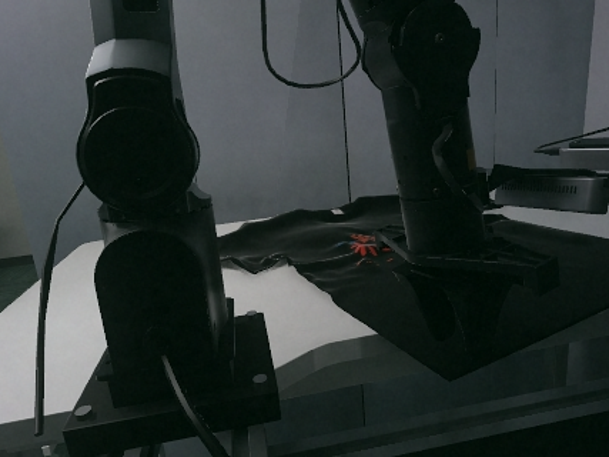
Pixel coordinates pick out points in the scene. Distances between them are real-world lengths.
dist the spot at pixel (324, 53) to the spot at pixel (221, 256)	0.599 m.
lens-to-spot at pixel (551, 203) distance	0.311 m.
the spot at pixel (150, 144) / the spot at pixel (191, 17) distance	0.841 m.
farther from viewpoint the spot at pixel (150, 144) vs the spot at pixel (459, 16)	The spot at pixel (459, 16).
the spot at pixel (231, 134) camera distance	0.995 m.
